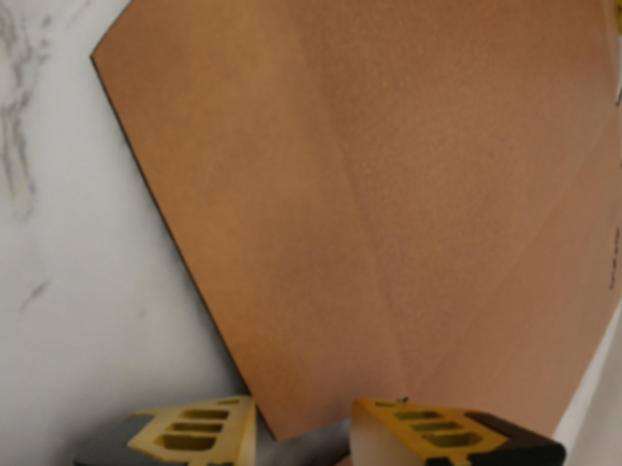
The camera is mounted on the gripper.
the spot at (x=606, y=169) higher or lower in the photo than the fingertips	Higher.
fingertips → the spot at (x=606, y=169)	27.2 centimeters.
